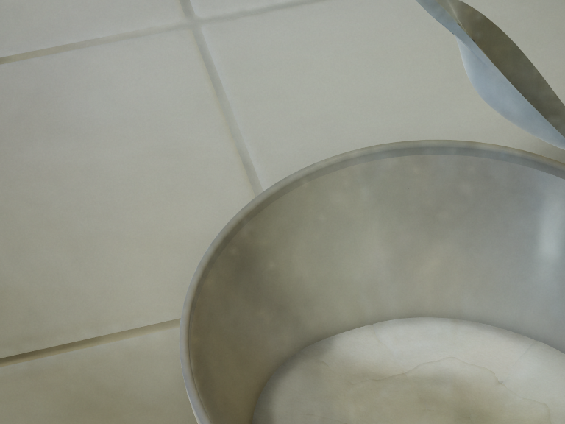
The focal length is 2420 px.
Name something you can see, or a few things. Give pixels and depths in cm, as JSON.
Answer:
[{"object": "spoon", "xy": [527, 107], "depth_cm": 50.0}]

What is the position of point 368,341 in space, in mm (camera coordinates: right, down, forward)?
(22, 32, 605)

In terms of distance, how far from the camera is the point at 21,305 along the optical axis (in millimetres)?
641

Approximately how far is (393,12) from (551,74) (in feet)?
0.171

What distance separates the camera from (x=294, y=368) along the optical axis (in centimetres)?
59.5

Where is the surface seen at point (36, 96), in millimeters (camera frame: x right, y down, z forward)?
(-71, -33, 695)

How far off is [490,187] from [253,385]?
7.7 cm

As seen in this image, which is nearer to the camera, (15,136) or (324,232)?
(324,232)

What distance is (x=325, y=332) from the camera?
604mm

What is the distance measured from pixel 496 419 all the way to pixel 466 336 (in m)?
0.029

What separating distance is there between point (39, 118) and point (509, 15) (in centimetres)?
14.3

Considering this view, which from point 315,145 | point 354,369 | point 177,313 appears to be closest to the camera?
point 354,369

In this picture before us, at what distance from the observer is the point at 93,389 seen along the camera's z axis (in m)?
0.621

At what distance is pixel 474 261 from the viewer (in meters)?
0.607

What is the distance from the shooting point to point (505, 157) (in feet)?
1.947

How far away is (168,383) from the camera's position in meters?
0.622

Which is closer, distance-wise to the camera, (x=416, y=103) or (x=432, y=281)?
(x=432, y=281)

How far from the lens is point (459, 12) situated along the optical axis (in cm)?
50.5
